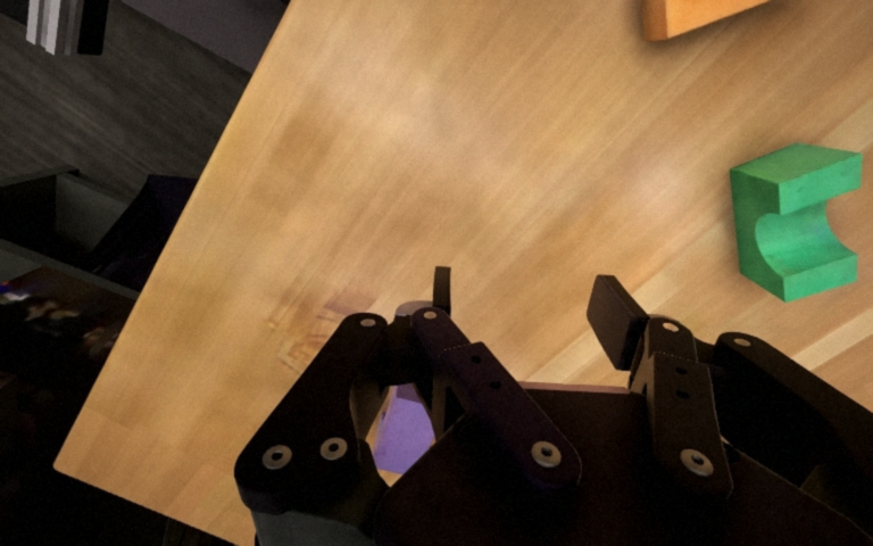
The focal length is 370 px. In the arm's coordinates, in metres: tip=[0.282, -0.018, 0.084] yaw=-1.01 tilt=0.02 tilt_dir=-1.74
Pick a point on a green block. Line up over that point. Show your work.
Green block: pixel (796, 256)
Spot straight below the gripper: (497, 226)
Error right in the picture ≈ 0.165 m
Error up in the picture ≈ 0.000 m
Picture right, in the arm's axes = (cos(yaw), sin(yaw)) = (cos(-1.01), sin(-1.01)) = (0.532, -0.847)
Picture up, in the arm's axes = (-sin(yaw), cos(yaw)) = (0.847, 0.532)
Move = error right * picture right + error up * picture up = 0.165 * (0.532, -0.847) + 0.000 * (0.847, 0.532) = (0.088, -0.140) m
Goal = tip + move = (0.282, -0.018) + (0.088, -0.140) = (0.370, -0.158) m
Distance to move = sqrt(0.088^2 + (-0.140)^2) = 0.165 m
Lined up before the move (within 0.02 m)? 0.165 >= 0.02, so no
